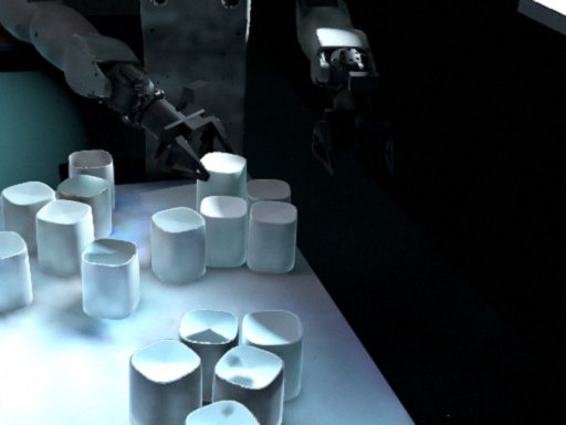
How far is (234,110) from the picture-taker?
1559 millimetres

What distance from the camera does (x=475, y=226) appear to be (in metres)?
2.599

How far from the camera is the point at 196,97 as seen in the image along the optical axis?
129.0 centimetres

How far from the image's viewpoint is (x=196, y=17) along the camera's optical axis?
1409mm

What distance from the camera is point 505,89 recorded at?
2370 millimetres

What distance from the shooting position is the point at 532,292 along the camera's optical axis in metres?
2.342

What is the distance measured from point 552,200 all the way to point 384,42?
112.5 cm

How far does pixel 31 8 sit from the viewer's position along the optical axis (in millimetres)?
1579

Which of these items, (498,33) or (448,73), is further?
(448,73)

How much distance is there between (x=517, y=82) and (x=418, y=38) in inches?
24.02

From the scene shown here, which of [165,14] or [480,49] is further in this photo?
[480,49]

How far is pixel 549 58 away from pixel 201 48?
108.2 cm

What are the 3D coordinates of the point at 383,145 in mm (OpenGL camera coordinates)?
(385, 257, -3198)

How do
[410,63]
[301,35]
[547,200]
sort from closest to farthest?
[301,35], [547,200], [410,63]

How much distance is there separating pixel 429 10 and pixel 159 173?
1.472 metres

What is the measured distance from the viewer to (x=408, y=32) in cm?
290.7

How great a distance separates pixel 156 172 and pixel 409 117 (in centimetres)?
154.3

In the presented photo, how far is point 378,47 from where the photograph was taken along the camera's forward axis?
315.1 centimetres

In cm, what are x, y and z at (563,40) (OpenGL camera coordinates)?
(71.0, 43.5, -210.5)

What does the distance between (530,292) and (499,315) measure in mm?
194

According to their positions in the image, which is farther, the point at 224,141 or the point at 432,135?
the point at 432,135

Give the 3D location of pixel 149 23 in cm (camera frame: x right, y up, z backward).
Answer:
(-22.8, 32.3, -142.3)

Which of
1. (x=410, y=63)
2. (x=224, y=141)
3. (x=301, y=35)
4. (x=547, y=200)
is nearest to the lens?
(x=224, y=141)
